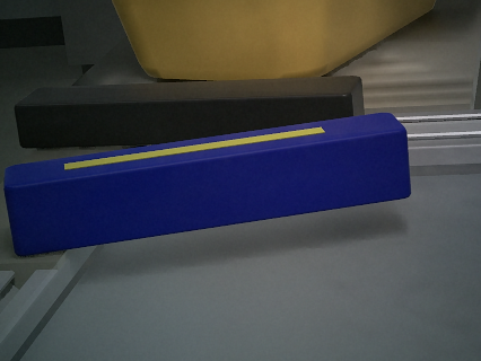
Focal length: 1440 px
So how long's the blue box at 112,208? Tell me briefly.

6.6 inches, roughly.

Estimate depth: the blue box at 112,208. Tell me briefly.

Maybe 23.3 inches.

